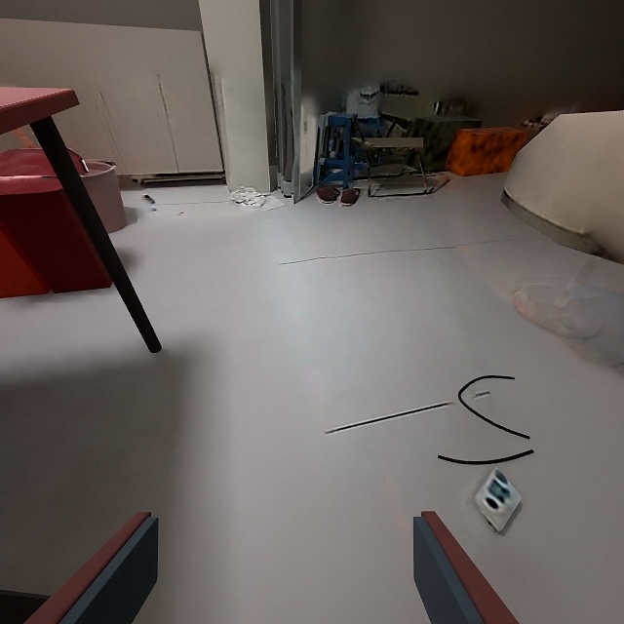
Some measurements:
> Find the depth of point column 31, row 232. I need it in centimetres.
Approximately 101.8 cm.
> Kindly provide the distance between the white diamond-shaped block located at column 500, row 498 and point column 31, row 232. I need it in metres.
Approximately 1.657 m.
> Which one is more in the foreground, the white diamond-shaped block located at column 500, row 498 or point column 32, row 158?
The white diamond-shaped block located at column 500, row 498.
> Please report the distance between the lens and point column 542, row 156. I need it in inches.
Approximately 33.3 in.
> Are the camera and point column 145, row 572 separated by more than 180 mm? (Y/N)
N.
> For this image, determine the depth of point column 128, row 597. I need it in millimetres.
Approximately 73 mm.
